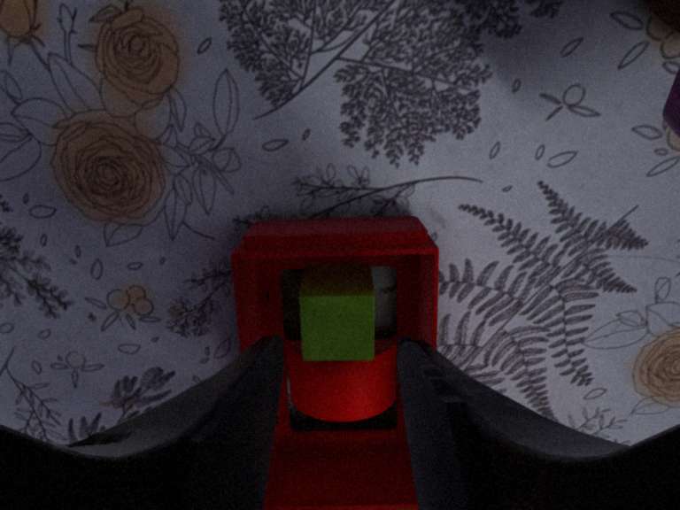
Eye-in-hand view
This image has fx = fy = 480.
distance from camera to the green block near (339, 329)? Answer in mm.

160 millimetres

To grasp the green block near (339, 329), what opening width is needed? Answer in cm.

2.5 centimetres

